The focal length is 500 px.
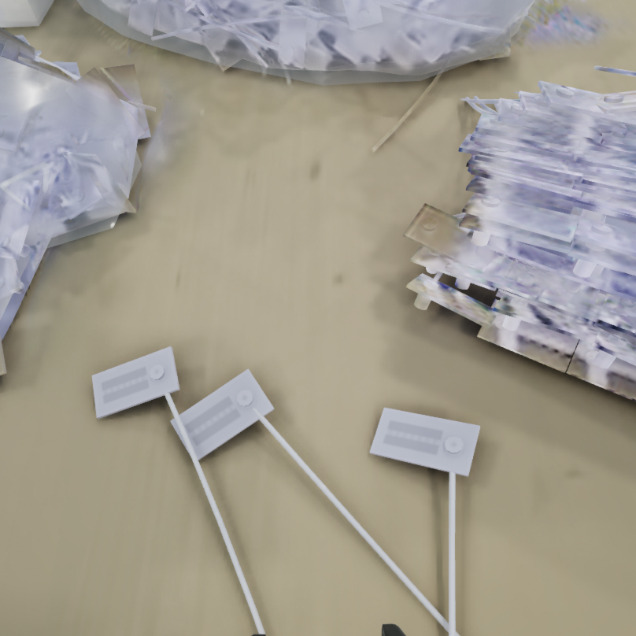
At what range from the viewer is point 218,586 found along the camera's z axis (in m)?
0.16

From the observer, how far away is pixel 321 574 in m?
0.17

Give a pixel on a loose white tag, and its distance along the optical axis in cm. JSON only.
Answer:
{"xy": [425, 449], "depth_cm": 18.6}

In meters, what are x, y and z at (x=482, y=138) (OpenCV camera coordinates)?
(0.064, -0.068, 0.206)

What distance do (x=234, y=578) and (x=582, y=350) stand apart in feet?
0.55

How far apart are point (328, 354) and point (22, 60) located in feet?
0.71

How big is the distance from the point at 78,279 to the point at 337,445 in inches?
6.34

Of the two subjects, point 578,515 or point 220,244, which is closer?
point 578,515

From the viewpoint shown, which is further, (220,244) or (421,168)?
(421,168)

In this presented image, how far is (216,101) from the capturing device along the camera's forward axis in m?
0.36

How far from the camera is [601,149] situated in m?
0.20

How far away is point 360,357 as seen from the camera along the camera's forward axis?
22.3 centimetres

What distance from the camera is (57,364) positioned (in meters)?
0.23

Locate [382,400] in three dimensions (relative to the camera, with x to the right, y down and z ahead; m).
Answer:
(0.027, 0.036, 0.209)

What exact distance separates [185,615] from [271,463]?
2.46 inches

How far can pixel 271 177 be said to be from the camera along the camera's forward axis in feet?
1.00

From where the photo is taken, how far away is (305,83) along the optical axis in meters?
0.37
